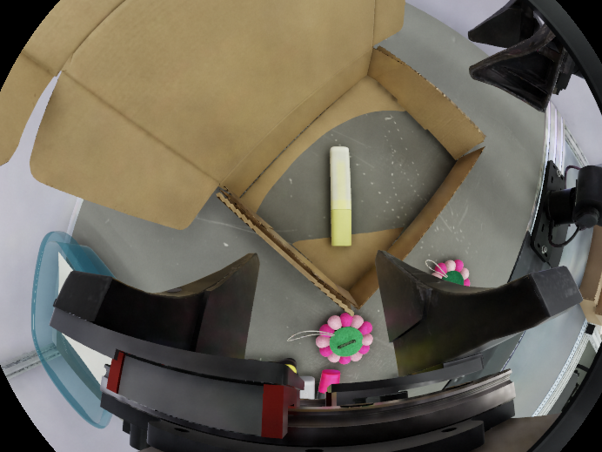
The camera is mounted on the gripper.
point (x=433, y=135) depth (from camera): 0.27 m
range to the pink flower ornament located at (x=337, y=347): 0.25 m
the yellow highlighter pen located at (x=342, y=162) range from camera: 0.26 m
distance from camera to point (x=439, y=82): 0.28 m
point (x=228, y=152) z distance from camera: 0.20 m
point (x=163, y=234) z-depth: 0.29 m
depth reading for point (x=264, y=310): 0.28 m
